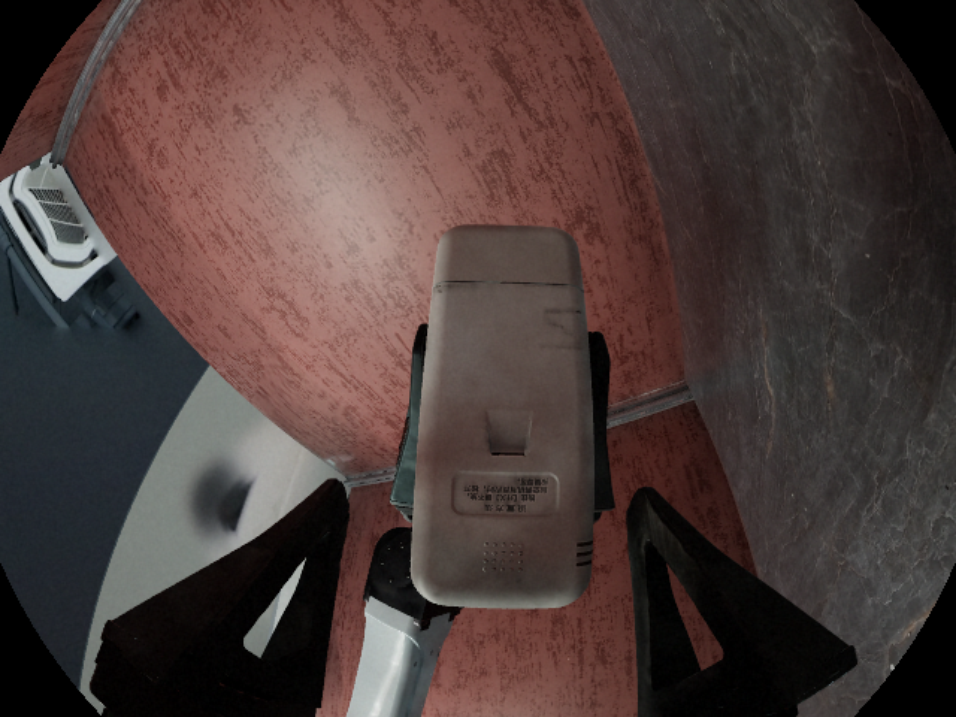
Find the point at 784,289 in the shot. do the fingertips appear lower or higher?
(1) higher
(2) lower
2
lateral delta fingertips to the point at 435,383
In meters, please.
0.018 meters to the left
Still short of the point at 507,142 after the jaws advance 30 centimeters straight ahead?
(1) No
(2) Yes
2
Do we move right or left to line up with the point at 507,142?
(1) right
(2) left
1
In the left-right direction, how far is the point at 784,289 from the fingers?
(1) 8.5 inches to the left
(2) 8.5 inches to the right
2
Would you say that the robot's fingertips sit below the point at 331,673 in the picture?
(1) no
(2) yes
1
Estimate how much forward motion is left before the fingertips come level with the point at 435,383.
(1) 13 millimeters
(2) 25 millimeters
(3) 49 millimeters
2
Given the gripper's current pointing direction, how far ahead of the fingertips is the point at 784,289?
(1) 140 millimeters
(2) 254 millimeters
1
